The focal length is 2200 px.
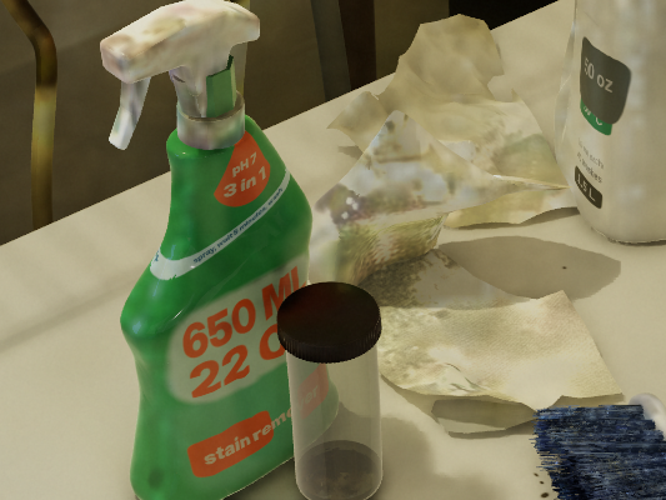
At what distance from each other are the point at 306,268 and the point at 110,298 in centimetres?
19.6

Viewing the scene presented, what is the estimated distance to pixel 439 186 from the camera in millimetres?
1177

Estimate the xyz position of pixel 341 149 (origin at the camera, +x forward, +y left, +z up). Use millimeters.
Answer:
(1354, -5, 62)

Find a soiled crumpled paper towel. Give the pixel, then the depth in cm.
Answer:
(525, 341), 118.8 cm

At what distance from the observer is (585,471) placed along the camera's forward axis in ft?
3.430

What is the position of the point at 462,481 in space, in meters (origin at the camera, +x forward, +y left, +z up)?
(1.110, -0.066, -0.117)

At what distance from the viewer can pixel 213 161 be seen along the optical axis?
100.8 centimetres

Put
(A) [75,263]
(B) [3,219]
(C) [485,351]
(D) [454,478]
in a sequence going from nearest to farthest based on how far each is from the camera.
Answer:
(D) [454,478], (C) [485,351], (A) [75,263], (B) [3,219]

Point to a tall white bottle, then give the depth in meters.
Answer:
(606, 110), 1.230 meters

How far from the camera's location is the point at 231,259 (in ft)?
3.417

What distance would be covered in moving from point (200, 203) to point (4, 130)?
25.42 inches

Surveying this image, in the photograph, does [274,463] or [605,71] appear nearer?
[274,463]

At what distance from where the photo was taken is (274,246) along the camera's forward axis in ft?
3.457

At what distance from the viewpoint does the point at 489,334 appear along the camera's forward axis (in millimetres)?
1202

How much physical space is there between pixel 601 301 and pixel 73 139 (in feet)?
1.926

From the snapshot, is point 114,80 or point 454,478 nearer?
point 454,478

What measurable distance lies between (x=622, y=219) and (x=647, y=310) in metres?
0.065

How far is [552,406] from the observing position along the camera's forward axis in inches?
45.41

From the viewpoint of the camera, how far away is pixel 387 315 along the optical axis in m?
1.213
